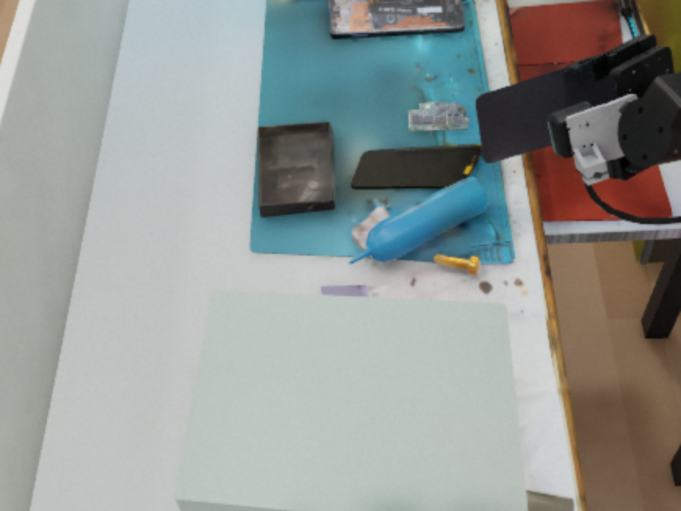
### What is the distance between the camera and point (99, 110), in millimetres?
Approx. 1130 mm

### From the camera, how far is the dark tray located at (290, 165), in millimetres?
Approx. 1096 mm

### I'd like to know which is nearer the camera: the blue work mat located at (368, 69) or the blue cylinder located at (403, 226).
The blue cylinder

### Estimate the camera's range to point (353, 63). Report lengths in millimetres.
Approx. 1202 mm

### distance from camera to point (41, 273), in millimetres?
Approx. 899 mm

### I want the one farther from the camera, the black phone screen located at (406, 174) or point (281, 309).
The black phone screen located at (406, 174)

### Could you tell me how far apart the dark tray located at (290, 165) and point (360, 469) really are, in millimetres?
Approx. 470 mm

